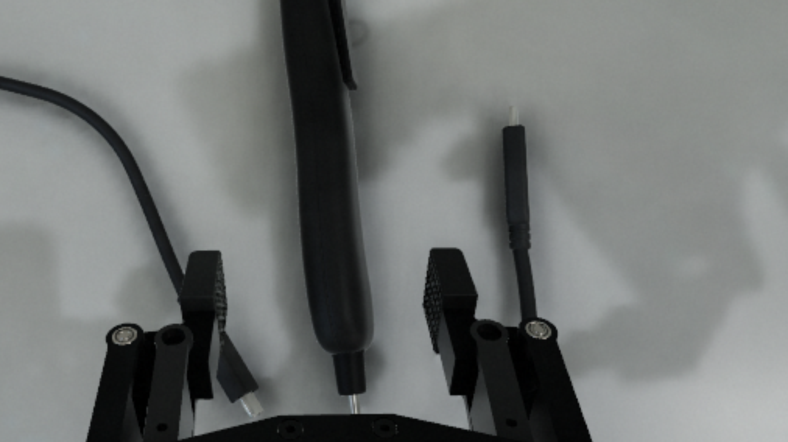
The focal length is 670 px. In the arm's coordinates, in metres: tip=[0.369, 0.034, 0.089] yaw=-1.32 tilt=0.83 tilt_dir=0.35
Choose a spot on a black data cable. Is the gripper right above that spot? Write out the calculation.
Black data cable: at (8, 84)
Where the gripper would land: (332, 297)
Gap right in the image ≈ -0.108 m
Gap up in the image ≈ 0.076 m
Image right, in the arm's axes = (cos(yaw), sin(yaw)) = (cos(-1.32), sin(-1.32)) = (0.248, -0.969)
Image up, in the arm's axes = (-sin(yaw), cos(yaw)) = (0.969, 0.248)
Move = gap right × image right + gap up × image up = -0.108 × (0.248, -0.969) + 0.076 × (0.969, 0.248) = (0.047, 0.123) m
Goal = tip + move = (0.369, 0.034) + (0.047, 0.123) = (0.416, 0.157) m
Length of the move = √(0.047² + 0.123²) = 0.132 m
Lined up (within 0.02 m)? 0.132 ≥ 0.02, so no
